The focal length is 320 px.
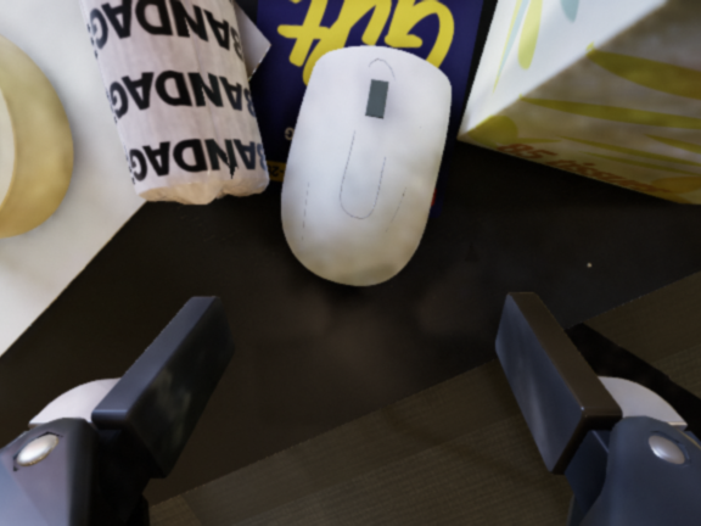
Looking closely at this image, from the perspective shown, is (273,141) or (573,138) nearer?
(573,138)

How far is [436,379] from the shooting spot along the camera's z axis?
167 mm

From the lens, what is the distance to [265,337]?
170 millimetres

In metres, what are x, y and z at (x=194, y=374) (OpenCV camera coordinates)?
(-0.036, 0.026, 0.078)

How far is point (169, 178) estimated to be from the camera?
0.356 ft

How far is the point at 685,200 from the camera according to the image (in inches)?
5.02

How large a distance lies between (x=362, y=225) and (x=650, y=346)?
1.205 metres

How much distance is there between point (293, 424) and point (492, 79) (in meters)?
0.188

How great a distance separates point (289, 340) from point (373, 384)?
0.166 feet

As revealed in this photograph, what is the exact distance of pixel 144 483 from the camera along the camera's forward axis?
0.209ft

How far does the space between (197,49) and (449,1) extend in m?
0.101

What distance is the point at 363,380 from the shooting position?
0.171m

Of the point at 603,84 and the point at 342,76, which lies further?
the point at 342,76

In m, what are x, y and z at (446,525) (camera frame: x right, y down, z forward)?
(0.337, 0.902, 1.062)

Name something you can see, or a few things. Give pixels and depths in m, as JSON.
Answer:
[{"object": "white computer mouse", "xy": [359, 115], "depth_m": 0.113}, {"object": "pale tape roll", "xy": [44, 135], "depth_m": 0.142}]

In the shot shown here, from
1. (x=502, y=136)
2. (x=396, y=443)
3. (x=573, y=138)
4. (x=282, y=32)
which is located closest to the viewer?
(x=573, y=138)

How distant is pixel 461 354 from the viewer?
0.534 feet

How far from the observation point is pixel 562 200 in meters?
0.143
